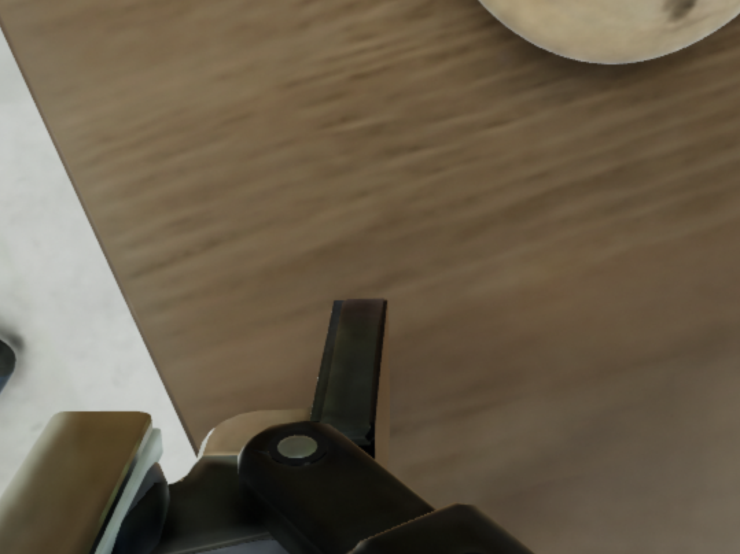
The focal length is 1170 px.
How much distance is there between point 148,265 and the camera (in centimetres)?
21.0

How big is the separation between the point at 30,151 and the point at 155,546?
879 mm

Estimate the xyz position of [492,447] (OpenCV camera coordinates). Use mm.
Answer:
(23, 33, 221)

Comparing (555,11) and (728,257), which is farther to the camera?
(728,257)

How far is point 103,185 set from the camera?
20.5cm

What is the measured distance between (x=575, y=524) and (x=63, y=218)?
2.620 feet

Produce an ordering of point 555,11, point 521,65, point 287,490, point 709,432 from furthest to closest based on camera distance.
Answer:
point 709,432 > point 521,65 > point 555,11 > point 287,490

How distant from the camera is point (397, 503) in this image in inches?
4.21

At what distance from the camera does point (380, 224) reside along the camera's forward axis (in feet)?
0.673

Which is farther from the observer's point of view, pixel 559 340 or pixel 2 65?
pixel 2 65

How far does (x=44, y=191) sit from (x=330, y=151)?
0.800 meters

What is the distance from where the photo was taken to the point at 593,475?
8.77 inches

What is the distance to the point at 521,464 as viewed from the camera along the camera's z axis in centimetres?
22.2

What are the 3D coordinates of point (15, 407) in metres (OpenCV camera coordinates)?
(-0.309, 0.114, 1.033)

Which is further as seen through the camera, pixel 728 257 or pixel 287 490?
pixel 728 257

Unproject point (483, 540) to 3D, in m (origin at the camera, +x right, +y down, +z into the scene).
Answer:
(0.009, 0.021, 0.094)

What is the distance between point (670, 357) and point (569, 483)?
0.106ft

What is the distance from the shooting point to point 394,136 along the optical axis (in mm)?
199

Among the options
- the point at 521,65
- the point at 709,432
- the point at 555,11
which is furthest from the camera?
the point at 709,432

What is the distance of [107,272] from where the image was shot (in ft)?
3.219

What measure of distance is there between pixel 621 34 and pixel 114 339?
87.9 cm

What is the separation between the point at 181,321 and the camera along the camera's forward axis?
0.214m

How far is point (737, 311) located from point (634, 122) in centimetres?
4.1
